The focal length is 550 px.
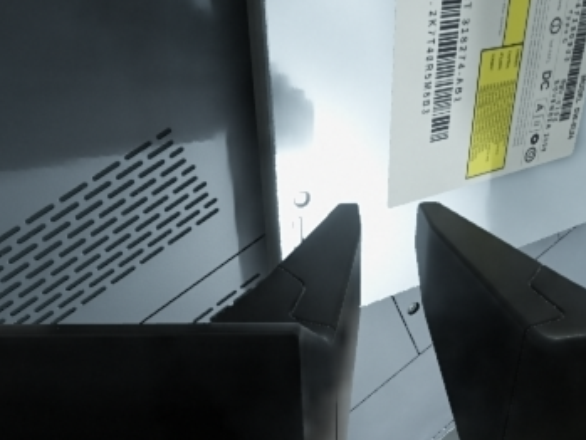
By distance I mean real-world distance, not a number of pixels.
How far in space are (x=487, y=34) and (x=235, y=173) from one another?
0.069 metres

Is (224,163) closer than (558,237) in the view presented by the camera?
Yes

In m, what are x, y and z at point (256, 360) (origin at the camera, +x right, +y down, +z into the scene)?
(-0.003, 0.010, 0.039)

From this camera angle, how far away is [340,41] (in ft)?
0.375

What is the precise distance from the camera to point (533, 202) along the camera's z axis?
16.7 centimetres

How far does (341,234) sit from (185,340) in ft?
0.179

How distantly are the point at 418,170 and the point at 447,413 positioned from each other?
12.9 cm

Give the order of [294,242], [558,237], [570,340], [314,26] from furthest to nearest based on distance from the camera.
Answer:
1. [558,237]
2. [294,242]
3. [314,26]
4. [570,340]

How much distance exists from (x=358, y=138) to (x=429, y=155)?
2.3cm

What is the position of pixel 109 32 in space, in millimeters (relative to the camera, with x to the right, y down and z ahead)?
(-34, -35, 107)

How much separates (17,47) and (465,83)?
3.81 inches

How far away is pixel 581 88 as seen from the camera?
0.508ft

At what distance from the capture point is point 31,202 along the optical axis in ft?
0.375

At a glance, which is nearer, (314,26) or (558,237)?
(314,26)

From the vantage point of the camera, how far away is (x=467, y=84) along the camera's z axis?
0.135 metres

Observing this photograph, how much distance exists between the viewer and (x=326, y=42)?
113mm

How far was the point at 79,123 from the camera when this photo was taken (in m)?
0.112

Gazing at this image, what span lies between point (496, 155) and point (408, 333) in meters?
0.075

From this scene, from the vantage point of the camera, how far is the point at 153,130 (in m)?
0.119

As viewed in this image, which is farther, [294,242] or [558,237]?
[558,237]

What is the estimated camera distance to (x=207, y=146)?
126 mm

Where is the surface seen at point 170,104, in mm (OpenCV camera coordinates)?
(-25, -24, 118)

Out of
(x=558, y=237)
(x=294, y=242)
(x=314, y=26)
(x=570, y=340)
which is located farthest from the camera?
(x=558, y=237)
